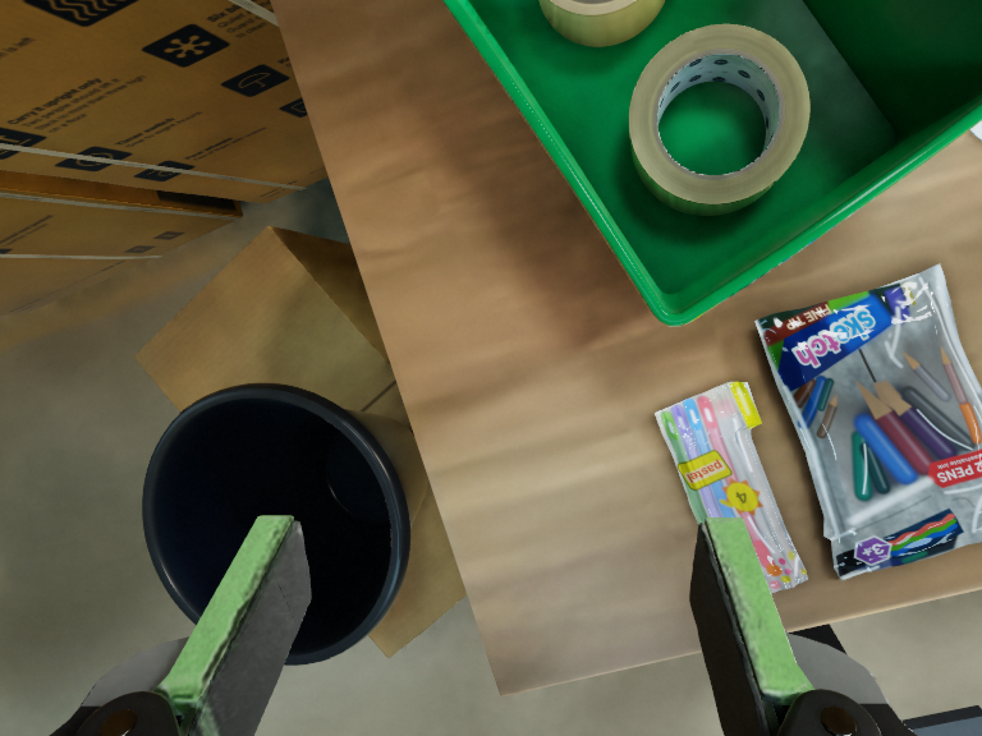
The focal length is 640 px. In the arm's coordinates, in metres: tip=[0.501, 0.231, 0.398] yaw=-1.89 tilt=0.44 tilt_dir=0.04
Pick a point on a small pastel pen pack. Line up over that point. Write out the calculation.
Small pastel pen pack: at (719, 424)
Spot straight below the gripper: (606, 379)
Offset right in the image ≈ 0.082 m
Offset up in the image ≈ -0.031 m
Image right, in the arm's axes = (cos(yaw), sin(yaw)) = (cos(-1.89), sin(-1.89)) = (-0.314, -0.949)
Image up, in the arm's axes = (-sin(yaw), cos(yaw)) = (0.949, -0.314)
Move = offset right · image right + offset up · image up = 0.082 · (-0.314, -0.949) + (-0.031) · (0.949, -0.314) = (-0.055, -0.068) m
Goal = tip + move = (0.501, 0.231) + (-0.055, -0.068) = (0.446, 0.163) m
Distance to move = √((-0.055)² + (-0.068)²) = 0.087 m
Already lined up (within 0.02 m)? 0.087 ≥ 0.02, so no
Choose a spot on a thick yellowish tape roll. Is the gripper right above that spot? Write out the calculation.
Thick yellowish tape roll: at (659, 171)
Spot straight below the gripper: (606, 379)
Offset right in the image ≈ 0.036 m
Offset up in the image ≈ 0.142 m
Image right, in the arm's axes = (cos(yaw), sin(yaw)) = (cos(-1.89), sin(-1.89)) = (-0.314, -0.949)
Image up, in the arm's axes = (-sin(yaw), cos(yaw)) = (0.949, -0.314)
Move = offset right · image right + offset up · image up = 0.036 · (-0.314, -0.949) + 0.142 · (0.949, -0.314) = (0.123, -0.079) m
Goal = tip + move = (0.501, 0.231) + (0.123, -0.079) = (0.624, 0.152) m
Distance to move = √(0.123² + (-0.079)²) = 0.146 m
Lined up (within 0.02 m)? 0.146 ≥ 0.02, so no
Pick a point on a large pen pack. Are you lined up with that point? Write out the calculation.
Large pen pack: at (911, 383)
Spot straight below the gripper: (606, 379)
Offset right in the image ≈ 0.206 m
Offset up in the image ≈ 0.002 m
Image right, in the arm's axes = (cos(yaw), sin(yaw)) = (cos(-1.89), sin(-1.89)) = (-0.314, -0.949)
Image up, in the arm's axes = (-sin(yaw), cos(yaw)) = (0.949, -0.314)
Move = offset right · image right + offset up · image up = 0.206 · (-0.314, -0.949) + 0.002 · (0.949, -0.314) = (-0.063, -0.196) m
Goal = tip + move = (0.501, 0.231) + (-0.063, -0.196) = (0.438, 0.035) m
Distance to move = √((-0.063)² + (-0.196)²) = 0.206 m
Lined up (within 0.02 m)? 0.206 ≥ 0.02, so no
